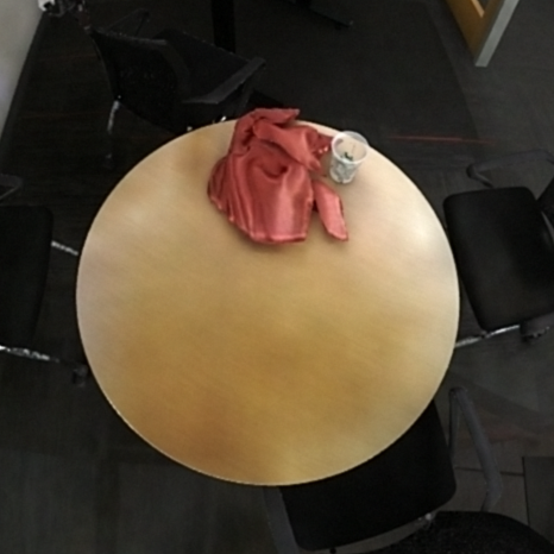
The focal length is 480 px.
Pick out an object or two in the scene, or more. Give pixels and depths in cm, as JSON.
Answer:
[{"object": "red cloth", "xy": [275, 165], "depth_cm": 114.9}, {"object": "black chair", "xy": [312, 522], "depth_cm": 113.4}]

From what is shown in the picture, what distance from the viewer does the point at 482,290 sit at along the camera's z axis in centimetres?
140.2

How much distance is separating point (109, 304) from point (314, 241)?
0.502 metres

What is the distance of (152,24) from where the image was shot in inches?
93.12

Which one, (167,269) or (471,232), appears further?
(471,232)

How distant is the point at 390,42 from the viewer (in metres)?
2.422

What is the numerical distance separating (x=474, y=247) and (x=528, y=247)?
20.9 cm

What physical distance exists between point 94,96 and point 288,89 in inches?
38.87

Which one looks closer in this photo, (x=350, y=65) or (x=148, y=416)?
(x=148, y=416)

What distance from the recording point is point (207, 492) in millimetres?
1582

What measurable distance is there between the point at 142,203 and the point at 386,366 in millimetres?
704

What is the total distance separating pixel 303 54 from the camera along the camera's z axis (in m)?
2.336

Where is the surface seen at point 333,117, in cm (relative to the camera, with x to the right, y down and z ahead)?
(28.5, -75.7, 219.1)

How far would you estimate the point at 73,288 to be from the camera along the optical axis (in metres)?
1.801

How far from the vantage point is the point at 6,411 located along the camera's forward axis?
5.247 feet

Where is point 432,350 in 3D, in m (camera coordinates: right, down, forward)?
(0.361, 0.174, 1.065)

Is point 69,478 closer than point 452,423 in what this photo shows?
No

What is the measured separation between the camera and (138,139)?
207.3 centimetres
